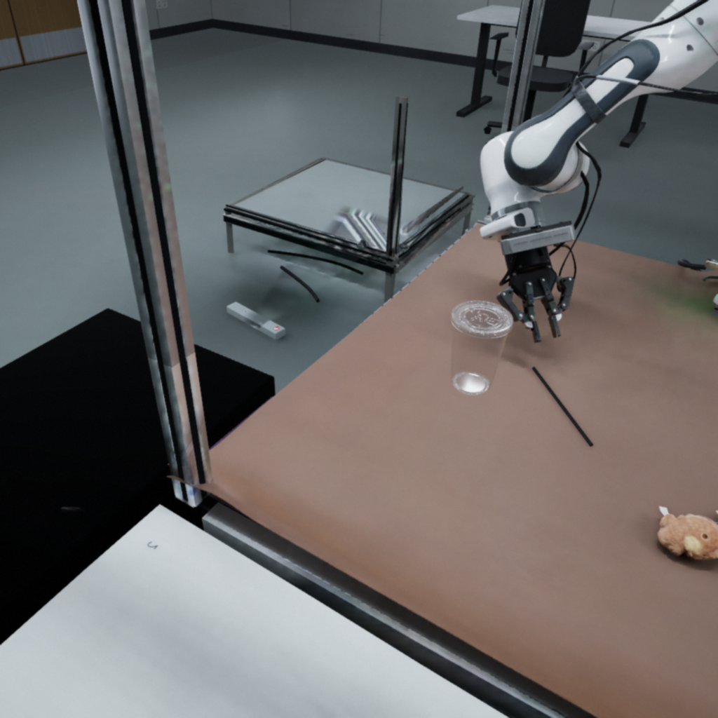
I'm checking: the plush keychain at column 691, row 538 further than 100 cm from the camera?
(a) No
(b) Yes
a
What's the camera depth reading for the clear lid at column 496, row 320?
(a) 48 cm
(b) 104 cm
b
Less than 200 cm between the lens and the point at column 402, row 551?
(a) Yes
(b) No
a
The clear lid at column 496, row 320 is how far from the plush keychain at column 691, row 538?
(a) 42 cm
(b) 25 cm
a
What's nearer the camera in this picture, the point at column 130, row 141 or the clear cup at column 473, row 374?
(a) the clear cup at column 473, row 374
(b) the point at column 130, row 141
b
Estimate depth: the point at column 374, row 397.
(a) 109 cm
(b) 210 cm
a
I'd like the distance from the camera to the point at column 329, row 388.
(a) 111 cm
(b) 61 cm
a
